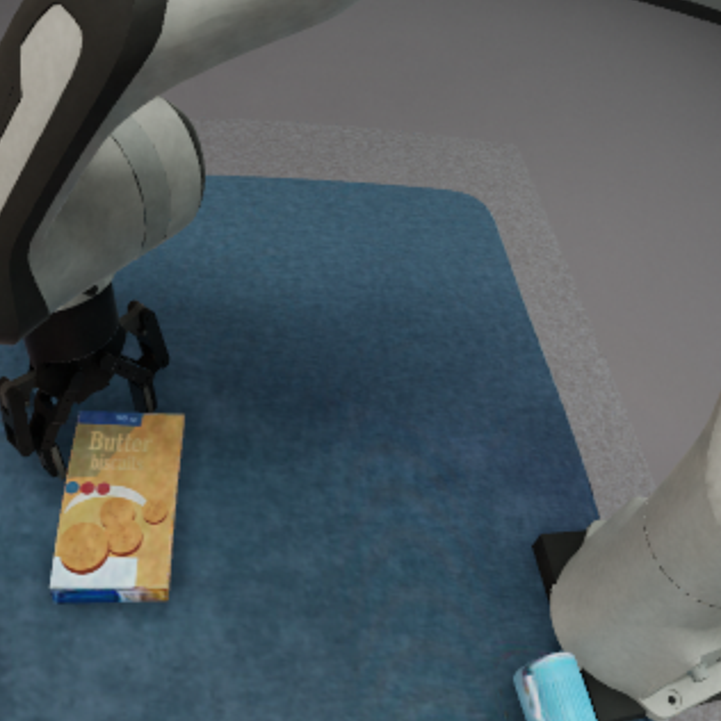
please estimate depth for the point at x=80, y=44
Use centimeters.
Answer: About 27.9 centimeters.
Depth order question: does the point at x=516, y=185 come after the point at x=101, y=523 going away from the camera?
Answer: Yes.
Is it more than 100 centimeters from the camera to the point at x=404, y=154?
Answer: Yes.
